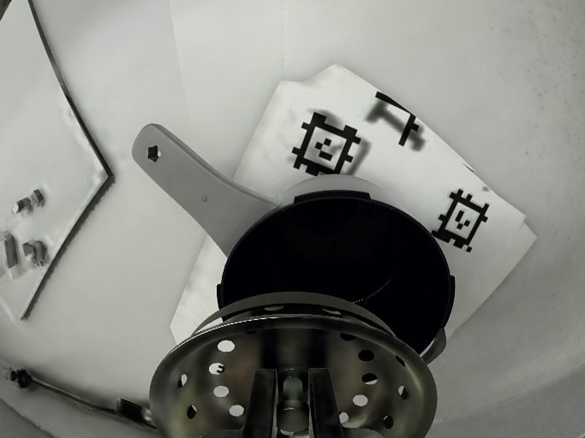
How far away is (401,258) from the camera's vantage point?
19.6 centimetres

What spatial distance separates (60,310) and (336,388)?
379 millimetres

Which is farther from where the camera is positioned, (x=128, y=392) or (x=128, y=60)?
(x=128, y=392)

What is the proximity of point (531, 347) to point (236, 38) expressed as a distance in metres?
0.404

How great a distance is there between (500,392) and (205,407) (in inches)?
13.92

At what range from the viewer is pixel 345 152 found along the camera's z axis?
18.1 cm

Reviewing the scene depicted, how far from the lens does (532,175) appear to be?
16.8cm

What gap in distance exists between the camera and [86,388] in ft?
1.129

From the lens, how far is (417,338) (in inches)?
5.59

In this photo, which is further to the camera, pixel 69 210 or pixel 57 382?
pixel 57 382

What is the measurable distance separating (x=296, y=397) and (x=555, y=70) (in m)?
0.276

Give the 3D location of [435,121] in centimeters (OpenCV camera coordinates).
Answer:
(9.6, -6.4, 16.9)

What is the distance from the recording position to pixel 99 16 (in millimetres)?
166

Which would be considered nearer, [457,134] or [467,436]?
[457,134]

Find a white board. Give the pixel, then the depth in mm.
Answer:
[44, 169], 209 mm

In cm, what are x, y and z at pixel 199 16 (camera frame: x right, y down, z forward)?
(-6.7, -14.4, 16.3)

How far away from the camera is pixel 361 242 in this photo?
7.76 inches

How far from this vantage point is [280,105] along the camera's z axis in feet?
0.579
